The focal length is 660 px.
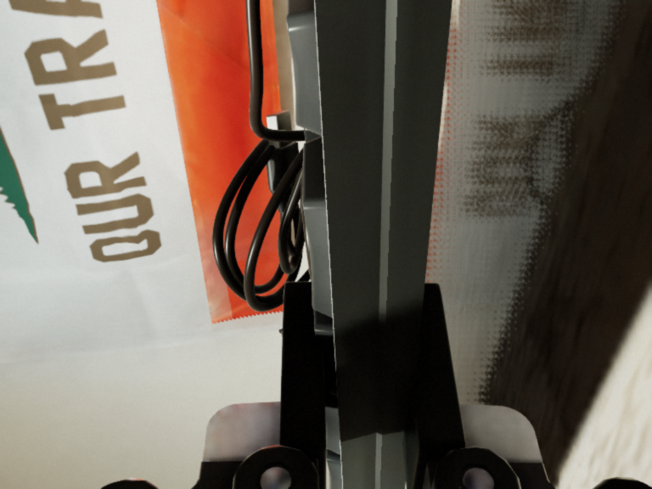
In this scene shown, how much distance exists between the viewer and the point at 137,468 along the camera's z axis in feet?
4.361

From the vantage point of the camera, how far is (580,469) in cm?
19.2

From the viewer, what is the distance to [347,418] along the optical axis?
116mm

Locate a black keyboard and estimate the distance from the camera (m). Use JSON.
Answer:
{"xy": [375, 63], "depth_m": 0.067}

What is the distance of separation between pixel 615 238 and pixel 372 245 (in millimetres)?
96

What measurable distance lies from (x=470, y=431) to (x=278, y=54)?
0.713m

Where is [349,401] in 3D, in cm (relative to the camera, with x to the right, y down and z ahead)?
(0.4, 2.7, 11.2)

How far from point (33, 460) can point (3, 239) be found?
0.636 meters

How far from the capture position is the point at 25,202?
0.770 metres

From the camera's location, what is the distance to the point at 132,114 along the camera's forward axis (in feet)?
2.404

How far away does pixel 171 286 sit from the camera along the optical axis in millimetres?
916

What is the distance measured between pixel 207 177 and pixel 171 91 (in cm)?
12.6

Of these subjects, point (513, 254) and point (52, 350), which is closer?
point (513, 254)

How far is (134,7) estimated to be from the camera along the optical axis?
671 mm

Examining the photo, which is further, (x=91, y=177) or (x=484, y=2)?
(x=91, y=177)

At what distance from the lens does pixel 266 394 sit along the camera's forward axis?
1.225 m

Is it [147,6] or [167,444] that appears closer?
[147,6]

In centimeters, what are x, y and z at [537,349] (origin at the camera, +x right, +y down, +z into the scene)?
(6.8, 3.4, 21.2)
